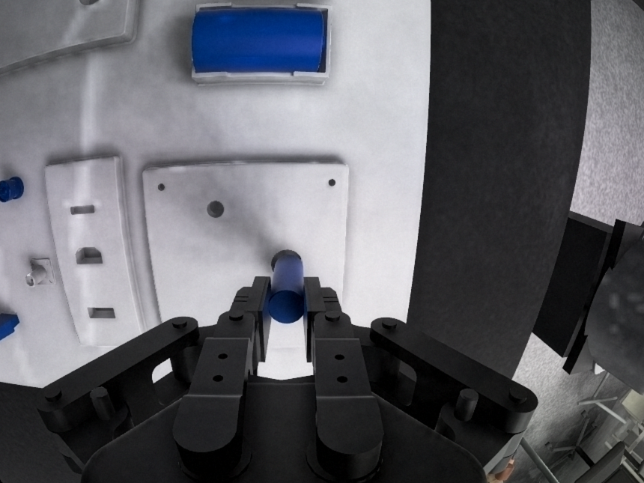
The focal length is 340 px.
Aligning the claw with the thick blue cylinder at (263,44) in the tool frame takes 0.01 m left and 0.11 m up.
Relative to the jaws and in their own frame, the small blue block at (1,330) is 0.20 m left, 0.03 m down and 0.01 m forward.
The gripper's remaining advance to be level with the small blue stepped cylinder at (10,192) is 0.02 m.
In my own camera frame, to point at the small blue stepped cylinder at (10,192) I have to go up.
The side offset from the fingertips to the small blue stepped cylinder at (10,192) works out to 0.16 m left.
